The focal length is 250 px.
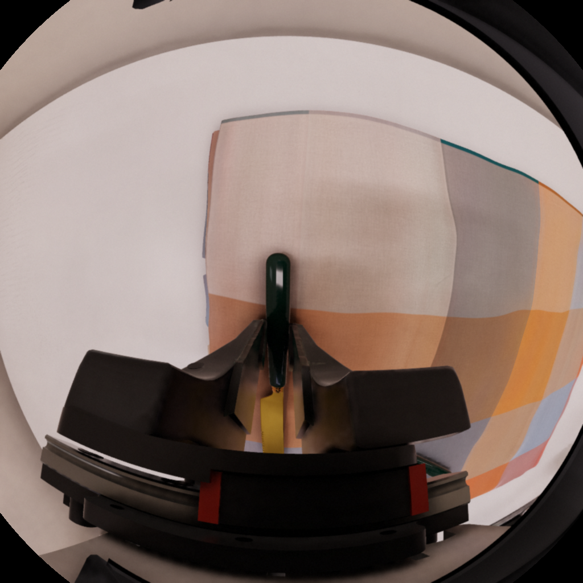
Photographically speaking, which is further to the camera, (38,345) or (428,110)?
(38,345)

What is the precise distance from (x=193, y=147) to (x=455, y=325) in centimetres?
21.6

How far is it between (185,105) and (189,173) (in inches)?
2.14

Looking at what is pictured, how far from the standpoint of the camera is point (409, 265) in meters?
0.147

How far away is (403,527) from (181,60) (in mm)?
251

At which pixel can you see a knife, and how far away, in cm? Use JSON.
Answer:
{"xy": [276, 327], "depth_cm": 14.4}

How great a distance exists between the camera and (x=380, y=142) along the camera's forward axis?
0.434 feet

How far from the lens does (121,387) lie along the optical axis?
3.2 cm

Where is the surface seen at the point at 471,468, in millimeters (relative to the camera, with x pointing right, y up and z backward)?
(208, -204, -187)

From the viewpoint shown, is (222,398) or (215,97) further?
(215,97)

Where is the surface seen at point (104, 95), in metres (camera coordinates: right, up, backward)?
(-0.156, 0.163, -0.122)

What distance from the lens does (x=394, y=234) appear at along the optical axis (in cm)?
14.4

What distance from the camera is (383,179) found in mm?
137

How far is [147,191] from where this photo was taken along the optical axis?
0.140 metres

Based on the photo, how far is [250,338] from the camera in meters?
0.111

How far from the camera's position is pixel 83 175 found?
0.135 metres

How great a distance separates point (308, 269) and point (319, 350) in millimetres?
59
